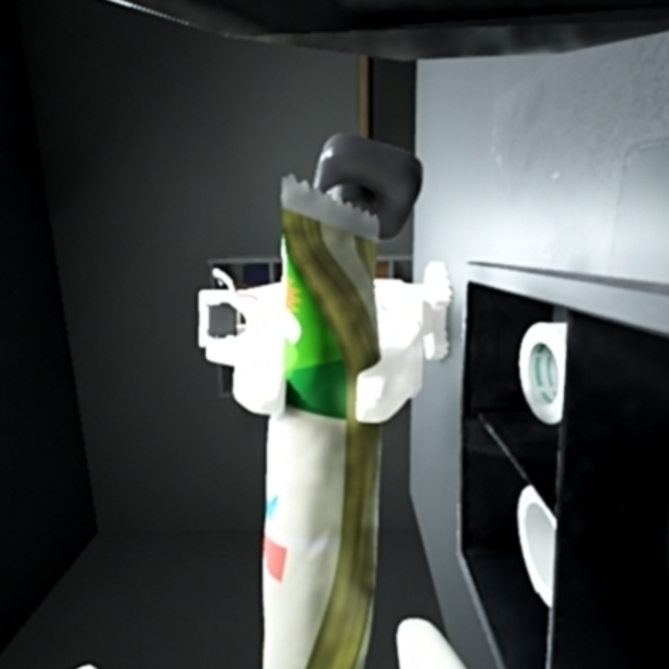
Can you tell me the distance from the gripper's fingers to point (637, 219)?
17 cm
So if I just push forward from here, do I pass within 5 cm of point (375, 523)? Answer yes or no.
yes
